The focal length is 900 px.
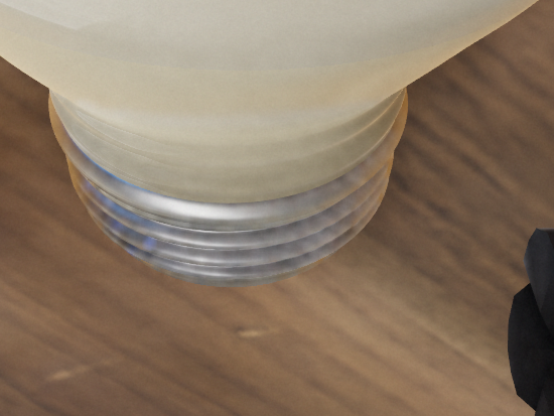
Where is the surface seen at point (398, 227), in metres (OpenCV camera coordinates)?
(0.019, 0.003, 0.146)

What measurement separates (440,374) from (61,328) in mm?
70

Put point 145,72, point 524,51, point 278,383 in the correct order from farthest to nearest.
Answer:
point 278,383 → point 524,51 → point 145,72

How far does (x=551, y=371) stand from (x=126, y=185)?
42 millimetres

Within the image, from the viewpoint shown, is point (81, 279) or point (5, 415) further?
point (5, 415)

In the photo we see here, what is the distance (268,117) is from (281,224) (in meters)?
0.024

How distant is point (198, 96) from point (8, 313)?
10.8cm

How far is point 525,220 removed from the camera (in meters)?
0.145

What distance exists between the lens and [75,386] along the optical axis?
17.0cm

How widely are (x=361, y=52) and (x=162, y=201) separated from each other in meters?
0.034

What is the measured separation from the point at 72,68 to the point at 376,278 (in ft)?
0.327

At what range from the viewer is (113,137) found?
0.264 ft

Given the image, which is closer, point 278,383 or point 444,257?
point 444,257

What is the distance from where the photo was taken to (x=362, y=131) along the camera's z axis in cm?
8.5

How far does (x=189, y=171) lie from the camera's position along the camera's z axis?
8.2cm

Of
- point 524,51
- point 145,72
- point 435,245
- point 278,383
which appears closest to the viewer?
point 145,72

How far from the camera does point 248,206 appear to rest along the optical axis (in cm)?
8.5

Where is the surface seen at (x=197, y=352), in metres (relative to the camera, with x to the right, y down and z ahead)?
(-0.014, 0.026, 0.165)

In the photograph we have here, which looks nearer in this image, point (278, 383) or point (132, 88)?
point (132, 88)

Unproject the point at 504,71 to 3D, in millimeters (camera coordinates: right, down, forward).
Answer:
(32, -19, 127)

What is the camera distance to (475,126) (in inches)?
5.25

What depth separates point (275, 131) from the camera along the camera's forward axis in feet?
0.238

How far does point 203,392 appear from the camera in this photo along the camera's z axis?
17.2cm
